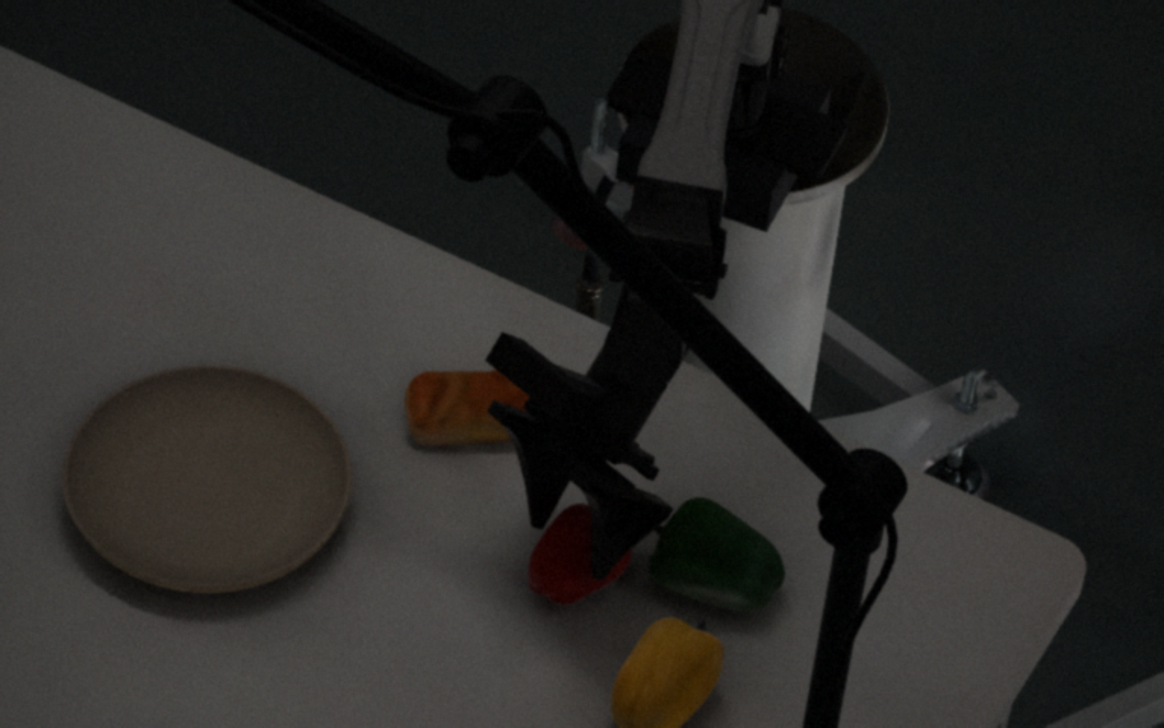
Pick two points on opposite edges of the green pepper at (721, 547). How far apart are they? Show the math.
Real span ≈ 6.9 cm
Edges: (696, 598), (737, 517)
Apparent span = √((737 − 696)² + (598 − 517)²) = 91 px
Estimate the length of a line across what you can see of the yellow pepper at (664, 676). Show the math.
Real span ≈ 6.7 cm
Edges: (630, 653), (703, 702)
Apparent span = √((703 − 630)² + (702 − 653)²) = 88 px
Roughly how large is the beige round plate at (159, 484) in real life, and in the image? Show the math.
Real span ≈ 22.1 cm
Edges: (62, 479), (351, 479)
Apparent span = 351 − 62 = 289 px
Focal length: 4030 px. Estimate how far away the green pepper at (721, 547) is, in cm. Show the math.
Distance from the camera = focal length × real span / apparent span = 4030 × 6.9 / 91 = 305.6 cm
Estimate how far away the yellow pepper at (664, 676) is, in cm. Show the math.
Distance from the camera = focal length × real span / apparent span = 4030 × 6.7 / 88 = 306.8 cm
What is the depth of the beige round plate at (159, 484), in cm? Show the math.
Distance from the camera = focal length × real span / apparent span = 4030 × 22.1 / 289 = 308.2 cm
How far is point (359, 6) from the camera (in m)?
4.690
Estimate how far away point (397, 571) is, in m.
3.090
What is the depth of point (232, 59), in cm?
461.8
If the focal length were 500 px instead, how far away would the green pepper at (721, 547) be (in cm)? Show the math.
Distance from the camera = focal length × real span / apparent span = 500 × 6.9 / 91 = 37.9 cm
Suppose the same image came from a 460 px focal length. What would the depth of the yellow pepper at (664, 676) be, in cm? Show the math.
Distance from the camera = focal length × real span / apparent span = 460 × 6.7 / 88 = 35.0 cm
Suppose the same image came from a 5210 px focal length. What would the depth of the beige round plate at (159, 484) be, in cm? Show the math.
Distance from the camera = focal length × real span / apparent span = 5210 × 22.1 / 289 = 398.4 cm
